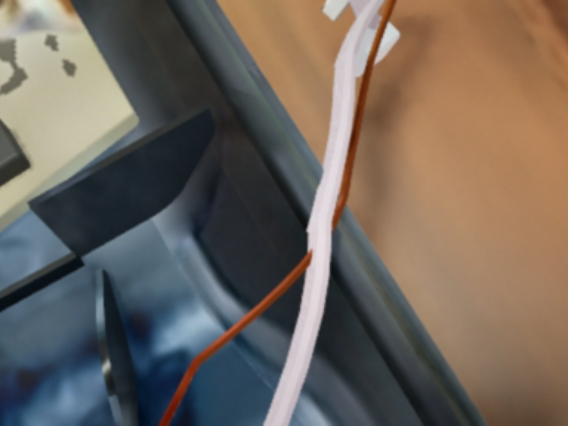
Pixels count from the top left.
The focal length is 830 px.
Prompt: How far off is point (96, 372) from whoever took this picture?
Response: About 17 cm.

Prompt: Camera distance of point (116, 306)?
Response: About 18 cm.

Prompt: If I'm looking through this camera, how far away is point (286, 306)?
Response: About 16 cm.

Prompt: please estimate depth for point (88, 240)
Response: About 18 cm.

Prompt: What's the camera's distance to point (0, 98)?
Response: About 19 cm.

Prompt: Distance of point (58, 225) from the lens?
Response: About 17 cm.

